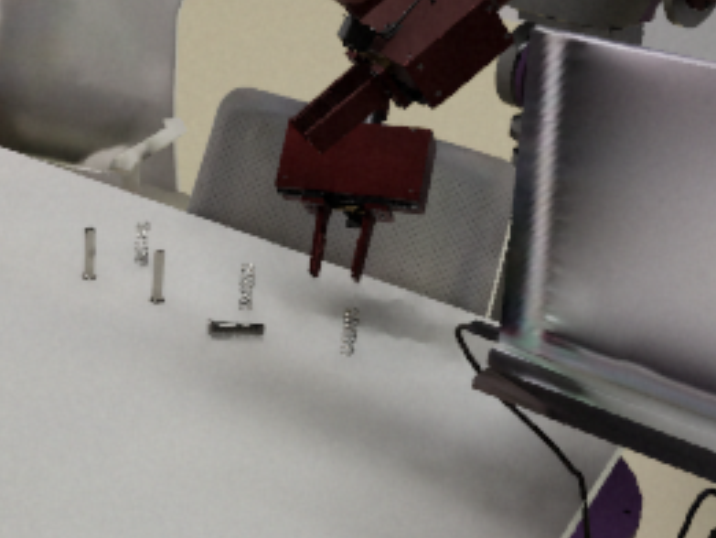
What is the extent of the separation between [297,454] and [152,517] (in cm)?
15.3

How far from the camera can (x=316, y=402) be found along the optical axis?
964 millimetres

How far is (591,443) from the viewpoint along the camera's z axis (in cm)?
96.1

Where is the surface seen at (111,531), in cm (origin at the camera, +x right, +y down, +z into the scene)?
(-18.5, 19.7, 74.9)

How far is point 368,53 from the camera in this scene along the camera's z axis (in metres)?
0.852

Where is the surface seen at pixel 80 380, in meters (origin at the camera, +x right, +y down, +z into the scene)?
(-0.259, 0.105, 0.943)

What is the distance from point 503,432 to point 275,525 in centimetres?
27.4

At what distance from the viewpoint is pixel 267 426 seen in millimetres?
911

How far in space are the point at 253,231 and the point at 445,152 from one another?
290 millimetres

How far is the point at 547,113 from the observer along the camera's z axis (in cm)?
67.3

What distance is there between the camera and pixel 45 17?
2.225 m

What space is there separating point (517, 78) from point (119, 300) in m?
0.656

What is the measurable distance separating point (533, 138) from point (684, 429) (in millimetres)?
227

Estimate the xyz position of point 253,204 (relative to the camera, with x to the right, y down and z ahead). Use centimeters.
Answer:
(-14.1, -8.6, 137.2)

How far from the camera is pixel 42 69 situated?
2244mm

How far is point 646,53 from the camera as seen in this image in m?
0.618

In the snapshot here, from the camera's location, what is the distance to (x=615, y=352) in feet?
2.376

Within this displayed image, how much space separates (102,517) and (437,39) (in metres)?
0.443
